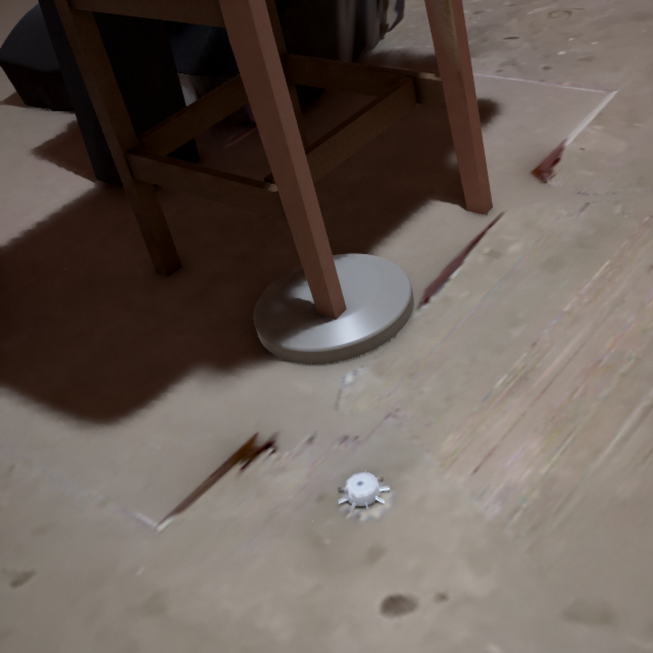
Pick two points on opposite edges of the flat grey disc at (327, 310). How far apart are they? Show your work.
True size ≈ 21.5 cm
Edge pixels: (257, 331), (411, 286)
Size in the image = √((411 - 257)² + (331 - 286)²) = 160 px
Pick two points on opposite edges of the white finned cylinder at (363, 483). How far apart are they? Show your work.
True size ≈ 3.7 cm
Edge pixels: (363, 472), (363, 505)
Size in the image = 505 - 472 = 33 px
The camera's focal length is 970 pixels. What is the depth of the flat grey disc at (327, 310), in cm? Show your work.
Distance from the camera = focal length × true size / size in the image = 970 × 21.5 / 160 = 130.3 cm
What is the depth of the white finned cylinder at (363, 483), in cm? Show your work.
Distance from the camera = focal length × true size / size in the image = 970 × 3.7 / 33 = 108.8 cm
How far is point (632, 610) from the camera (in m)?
0.869
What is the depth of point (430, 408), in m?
1.137
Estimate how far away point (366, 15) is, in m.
1.979
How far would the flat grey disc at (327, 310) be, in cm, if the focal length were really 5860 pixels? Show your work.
Distance from the camera = focal length × true size / size in the image = 5860 × 21.5 / 160 = 787.4 cm
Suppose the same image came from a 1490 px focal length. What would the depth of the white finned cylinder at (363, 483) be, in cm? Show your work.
Distance from the camera = focal length × true size / size in the image = 1490 × 3.7 / 33 = 167.1 cm
